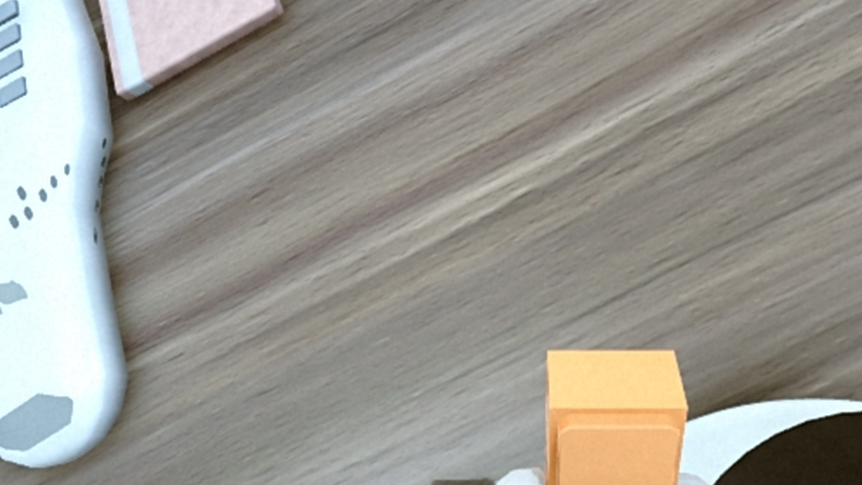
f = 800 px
the remote control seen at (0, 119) horizontal side vs hand: Left
the remote control ahead of fingertips along the approach axis: 21 centimeters
